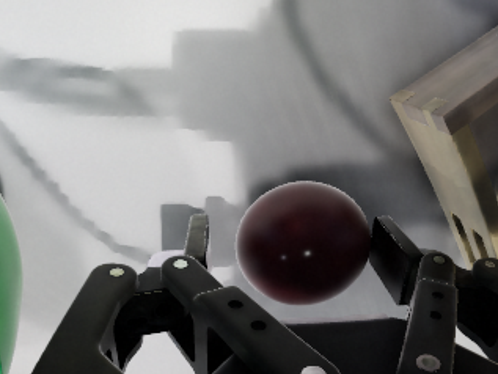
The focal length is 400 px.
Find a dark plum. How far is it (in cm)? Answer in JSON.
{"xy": [275, 250], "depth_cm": 14.3}
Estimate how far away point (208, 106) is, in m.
0.175
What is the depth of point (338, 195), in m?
0.151
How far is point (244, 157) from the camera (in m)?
0.182
